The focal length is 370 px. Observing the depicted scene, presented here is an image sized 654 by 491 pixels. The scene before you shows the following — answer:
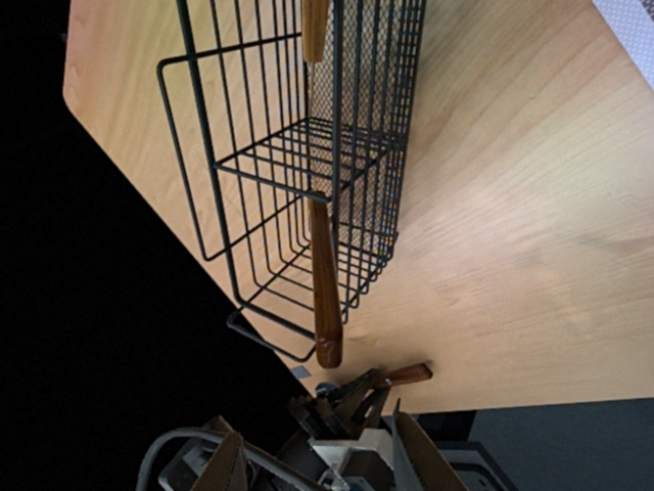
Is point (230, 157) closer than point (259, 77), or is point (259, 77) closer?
point (230, 157)

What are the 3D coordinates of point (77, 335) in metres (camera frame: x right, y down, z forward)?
(-0.842, 0.301, 1.257)

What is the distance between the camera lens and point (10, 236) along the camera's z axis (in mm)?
1229

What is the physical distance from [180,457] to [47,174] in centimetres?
139.9

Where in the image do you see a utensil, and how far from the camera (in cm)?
[329, 328], 11.7 cm

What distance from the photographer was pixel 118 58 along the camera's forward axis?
0.406 m

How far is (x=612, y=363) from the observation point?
27.9 cm

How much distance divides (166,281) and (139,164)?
3.574ft

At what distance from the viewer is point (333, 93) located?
0.145 meters

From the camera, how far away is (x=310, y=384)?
21.69 inches

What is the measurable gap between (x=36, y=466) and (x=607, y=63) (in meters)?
1.471

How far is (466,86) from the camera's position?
0.774 feet

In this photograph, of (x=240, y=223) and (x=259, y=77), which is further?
(x=240, y=223)

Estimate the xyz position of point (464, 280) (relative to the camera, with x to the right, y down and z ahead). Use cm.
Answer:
(11.5, 2.9, 31.2)

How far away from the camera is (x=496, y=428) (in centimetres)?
133.9

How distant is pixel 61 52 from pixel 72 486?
62.64 inches

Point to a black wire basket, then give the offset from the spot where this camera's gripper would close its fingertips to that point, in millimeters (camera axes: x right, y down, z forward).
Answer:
(185, 15), offset (-60, -152, 67)

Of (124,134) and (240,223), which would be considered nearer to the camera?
(240,223)

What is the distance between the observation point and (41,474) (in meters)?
1.052
